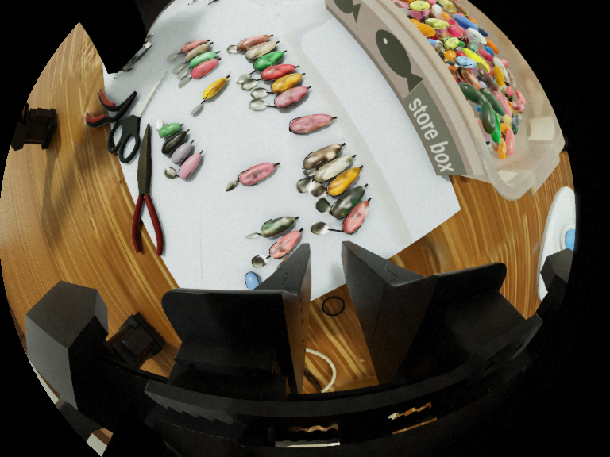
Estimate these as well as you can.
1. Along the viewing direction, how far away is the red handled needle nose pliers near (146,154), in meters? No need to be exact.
0.17 m
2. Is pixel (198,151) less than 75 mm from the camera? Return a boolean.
false
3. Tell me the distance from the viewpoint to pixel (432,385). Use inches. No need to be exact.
1 in
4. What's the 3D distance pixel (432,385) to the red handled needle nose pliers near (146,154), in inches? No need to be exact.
10 in
